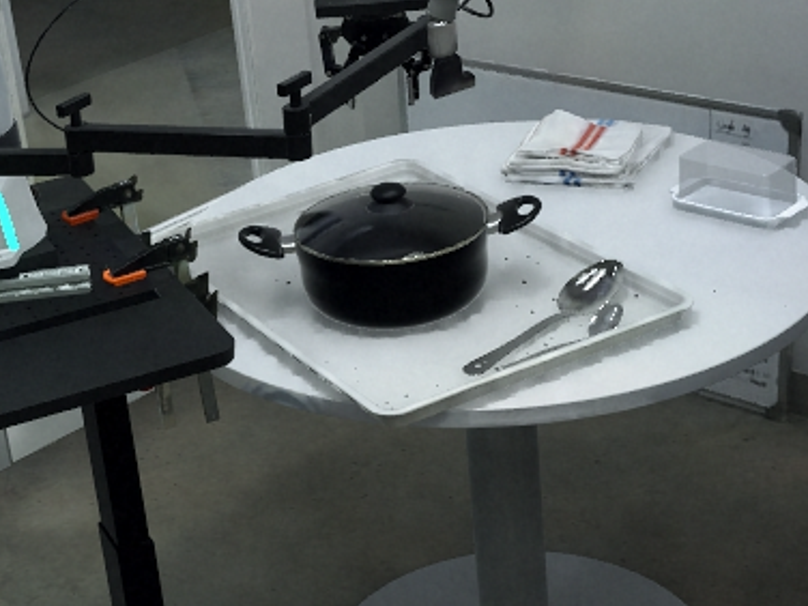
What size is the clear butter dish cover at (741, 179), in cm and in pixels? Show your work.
Real span ≈ 15.3 cm
Edges: (679, 167), (796, 190)
Span in the image = √((796 − 679)² + (190 − 167)²) = 119 px
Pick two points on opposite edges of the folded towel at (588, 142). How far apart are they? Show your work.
Real span ≈ 16.8 cm
Edges: (522, 138), (635, 145)
Span in the image = √((635 − 522)² + (145 − 138)²) = 113 px
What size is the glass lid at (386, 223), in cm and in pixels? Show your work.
Real span ≈ 24.6 cm
Edges: (294, 223), (487, 223)
Span in the image = 487 − 294 = 193 px
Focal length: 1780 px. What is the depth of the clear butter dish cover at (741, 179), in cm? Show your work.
Depth = focal length × real span ÷ span in the image = 1780 × 15.3 ÷ 119 = 228.9 cm
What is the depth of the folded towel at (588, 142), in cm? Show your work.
Depth = focal length × real span ÷ span in the image = 1780 × 16.8 ÷ 113 = 264.6 cm
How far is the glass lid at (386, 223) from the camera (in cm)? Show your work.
Depth = focal length × real span ÷ span in the image = 1780 × 24.6 ÷ 193 = 226.9 cm
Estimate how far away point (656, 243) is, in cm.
233.9
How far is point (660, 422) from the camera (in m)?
3.298
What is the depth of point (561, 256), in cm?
233.3
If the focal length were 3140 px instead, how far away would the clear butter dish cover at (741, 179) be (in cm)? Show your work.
Depth = focal length × real span ÷ span in the image = 3140 × 15.3 ÷ 119 = 403.7 cm
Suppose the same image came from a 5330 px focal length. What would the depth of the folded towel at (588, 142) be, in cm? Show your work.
Depth = focal length × real span ÷ span in the image = 5330 × 16.8 ÷ 113 = 792.4 cm
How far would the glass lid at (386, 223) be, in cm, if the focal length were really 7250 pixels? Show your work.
Depth = focal length × real span ÷ span in the image = 7250 × 24.6 ÷ 193 = 924.1 cm
